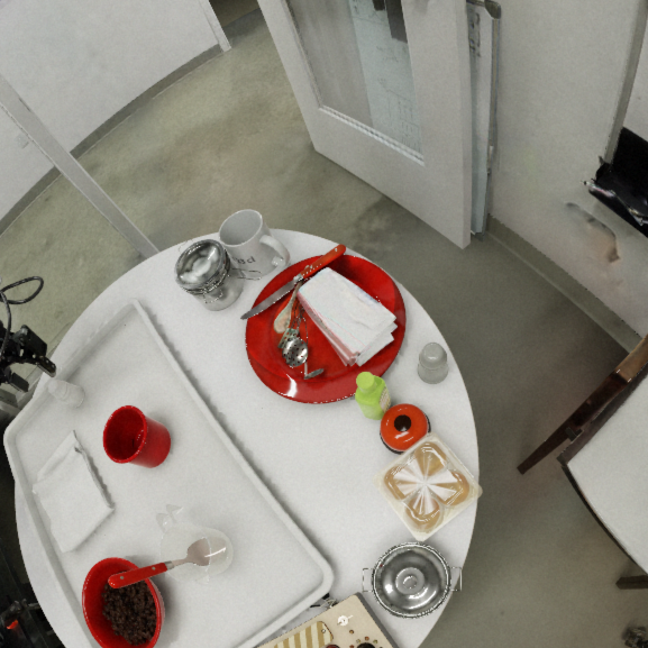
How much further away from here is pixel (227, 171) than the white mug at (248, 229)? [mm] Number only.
1347
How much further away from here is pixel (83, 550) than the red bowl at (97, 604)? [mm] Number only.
85
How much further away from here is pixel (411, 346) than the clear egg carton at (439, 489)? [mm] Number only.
167
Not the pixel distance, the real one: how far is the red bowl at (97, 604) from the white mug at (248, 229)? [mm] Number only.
699
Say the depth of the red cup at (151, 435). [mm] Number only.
602
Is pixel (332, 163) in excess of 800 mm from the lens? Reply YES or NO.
YES
